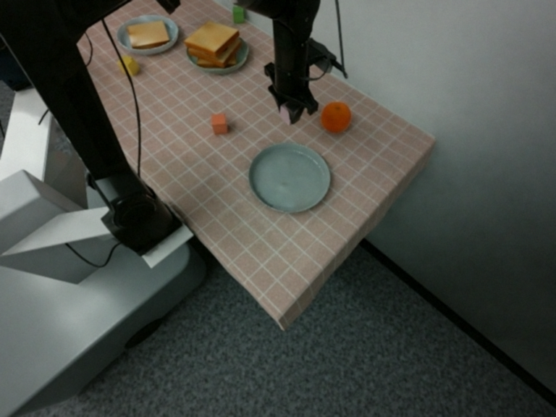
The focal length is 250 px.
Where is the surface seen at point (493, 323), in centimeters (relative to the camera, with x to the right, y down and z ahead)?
(83.4, 44.7, 97.2)

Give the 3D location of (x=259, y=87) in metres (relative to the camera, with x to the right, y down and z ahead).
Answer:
(-0.052, -0.342, 0.707)

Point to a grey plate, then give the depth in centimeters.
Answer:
[296, 180], 57.0 centimeters

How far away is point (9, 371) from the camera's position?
2.379ft

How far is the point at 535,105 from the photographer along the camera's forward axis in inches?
18.73

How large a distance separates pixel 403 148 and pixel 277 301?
48.1 centimetres

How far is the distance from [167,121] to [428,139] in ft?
2.198

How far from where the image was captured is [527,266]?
70.7 centimetres

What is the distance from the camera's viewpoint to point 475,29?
1.530ft

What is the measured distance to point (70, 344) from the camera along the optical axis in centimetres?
76.0

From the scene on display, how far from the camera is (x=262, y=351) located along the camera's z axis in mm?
1071

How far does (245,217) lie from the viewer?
0.530 metres

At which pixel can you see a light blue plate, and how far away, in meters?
(121,31), 0.777 meters

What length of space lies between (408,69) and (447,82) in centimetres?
9.1

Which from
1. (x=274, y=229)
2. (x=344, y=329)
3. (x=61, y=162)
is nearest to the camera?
(x=274, y=229)

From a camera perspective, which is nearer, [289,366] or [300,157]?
[300,157]

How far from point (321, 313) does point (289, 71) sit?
1027mm

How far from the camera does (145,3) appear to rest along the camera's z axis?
872 millimetres

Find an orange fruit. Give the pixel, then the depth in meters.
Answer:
(340, 113), 0.597 meters

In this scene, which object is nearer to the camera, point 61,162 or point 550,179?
point 550,179
